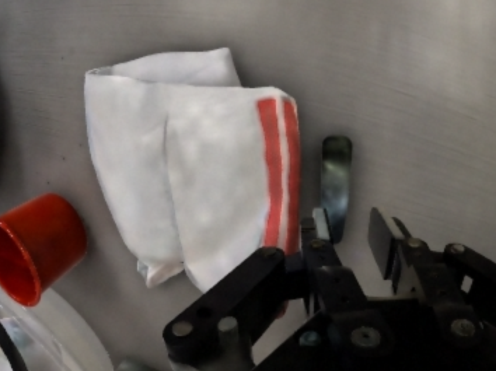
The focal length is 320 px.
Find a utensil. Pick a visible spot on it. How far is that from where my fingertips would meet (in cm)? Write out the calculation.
Where the fingertips would meet: at (348, 223), depth ≈ 16.6 cm
Utensil: at (329, 168), depth ≈ 19.9 cm
Ahead = object depth − fingertip depth = 19.9 − 16.6 = 3.3 cm
Right of the fingertips ≈ -0.3 cm
Down from the fingertips ≈ -3.2 cm
Total distance = √(ahead² + right² + down²) = √(3.3² + (-0.3)² + (-3.2)²) = 4.6 cm
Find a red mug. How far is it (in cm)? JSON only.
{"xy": [52, 242], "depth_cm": 23.6}
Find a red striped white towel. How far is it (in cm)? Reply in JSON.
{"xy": [168, 203], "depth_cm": 22.8}
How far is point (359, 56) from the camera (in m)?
0.18
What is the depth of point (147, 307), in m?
0.30
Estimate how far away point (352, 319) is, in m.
0.07
